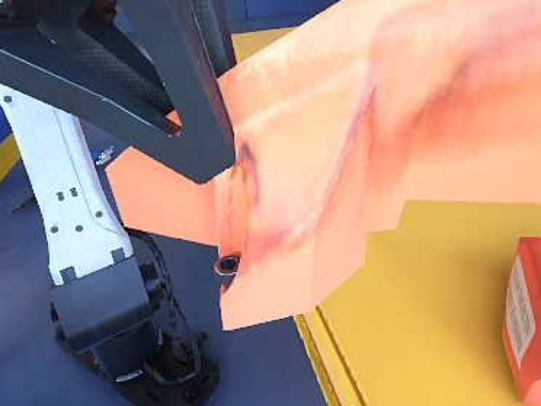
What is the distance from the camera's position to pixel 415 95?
71 millimetres

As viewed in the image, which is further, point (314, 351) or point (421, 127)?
point (314, 351)

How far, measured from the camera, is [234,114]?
8.2 cm

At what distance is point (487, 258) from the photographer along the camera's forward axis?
23.7cm

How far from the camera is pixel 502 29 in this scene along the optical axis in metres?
0.06

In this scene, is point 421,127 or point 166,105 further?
point 166,105

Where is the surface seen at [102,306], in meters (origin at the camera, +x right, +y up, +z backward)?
(-0.140, -0.079, -0.286)

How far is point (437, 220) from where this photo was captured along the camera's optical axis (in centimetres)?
27.0

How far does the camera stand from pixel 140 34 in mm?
66

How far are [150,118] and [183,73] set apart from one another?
18 mm

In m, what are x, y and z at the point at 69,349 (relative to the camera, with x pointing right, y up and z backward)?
(-0.229, -0.157, -0.397)

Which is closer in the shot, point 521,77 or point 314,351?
point 521,77

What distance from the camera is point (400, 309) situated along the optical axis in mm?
212

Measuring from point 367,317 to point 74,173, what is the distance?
0.795 ft

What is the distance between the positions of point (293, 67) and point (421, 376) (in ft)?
0.57

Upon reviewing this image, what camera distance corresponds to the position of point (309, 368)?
0.39 metres

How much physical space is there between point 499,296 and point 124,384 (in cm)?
34.2

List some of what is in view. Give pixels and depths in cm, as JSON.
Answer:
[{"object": "orange cover", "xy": [531, 61], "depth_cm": 6.2}]
